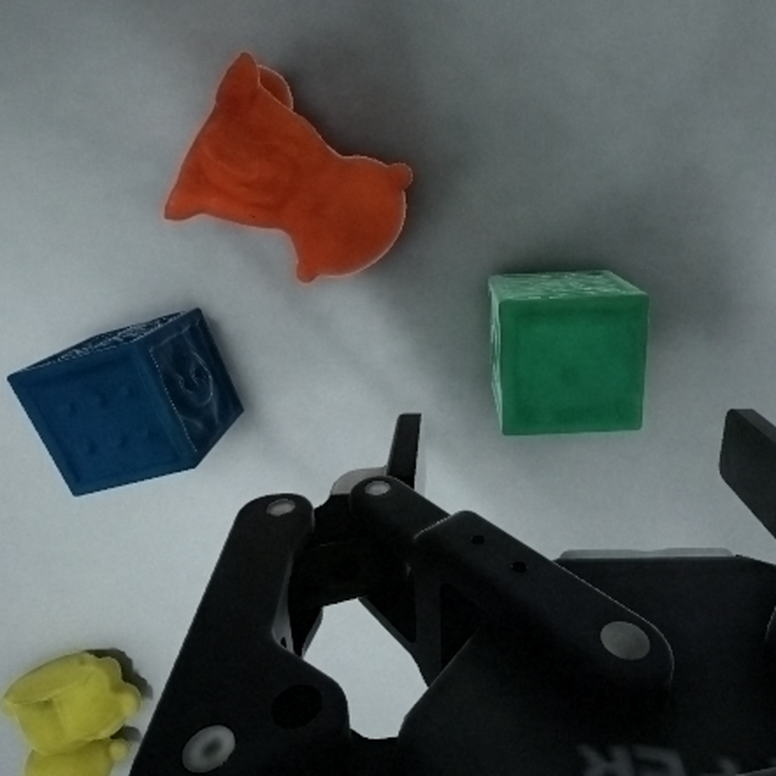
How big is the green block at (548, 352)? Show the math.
True size ≈ 6.5 cm
Endpoints: (491, 355), (645, 349)
Size in the image = √((645 − 491)² + (355 − 349)²) = 154 px
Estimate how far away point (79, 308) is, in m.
0.254
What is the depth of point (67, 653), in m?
0.317
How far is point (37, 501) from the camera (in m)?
0.286
